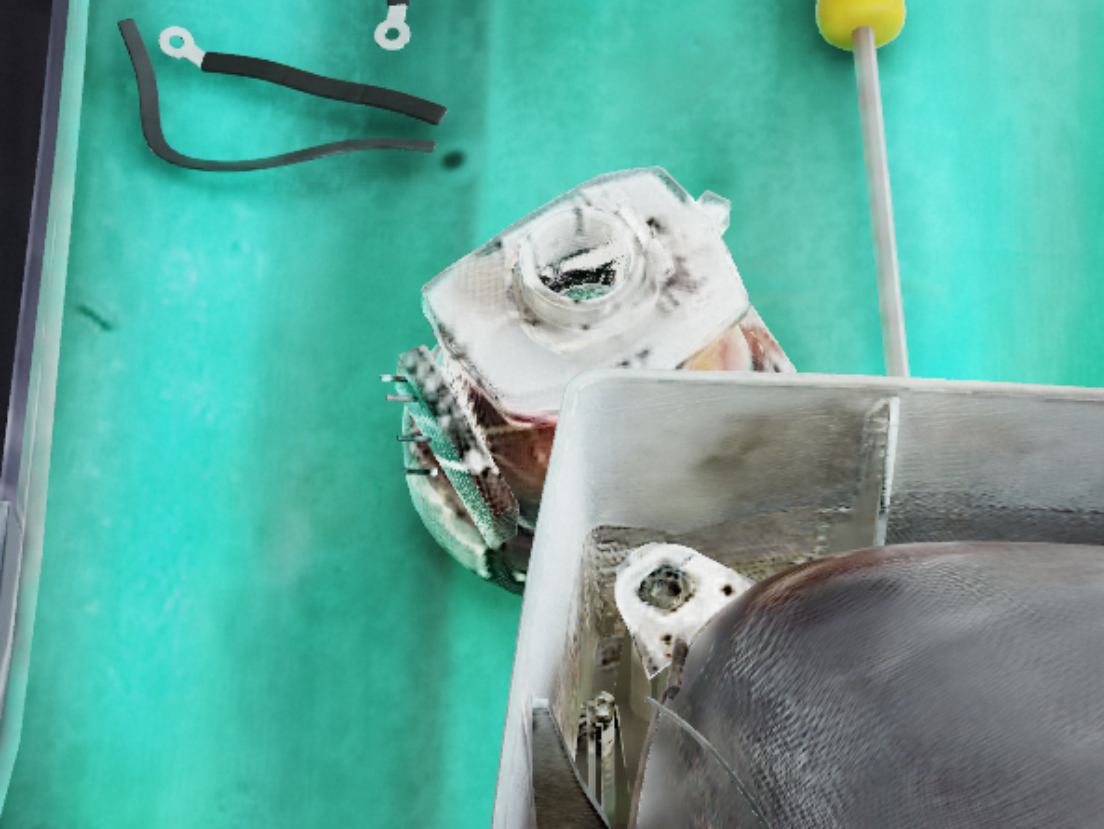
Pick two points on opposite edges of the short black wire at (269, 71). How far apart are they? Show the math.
Real span ≈ 7.9 cm
Endpoints: (158, 39), (441, 122)
Apparent span = sqrt((441 - 158)^2 + (122 - 39)^2) = 295 px
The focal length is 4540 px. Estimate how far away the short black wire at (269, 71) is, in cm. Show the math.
Distance from the camera = focal length * real span / apparent span = 4540 * 7.9 / 295 = 121.6 cm
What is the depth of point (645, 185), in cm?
106.8
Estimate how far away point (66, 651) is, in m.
1.10
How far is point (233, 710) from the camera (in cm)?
109.2
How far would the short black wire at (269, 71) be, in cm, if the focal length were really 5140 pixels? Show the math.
Distance from the camera = focal length * real span / apparent span = 5140 * 7.9 / 295 = 137.6 cm
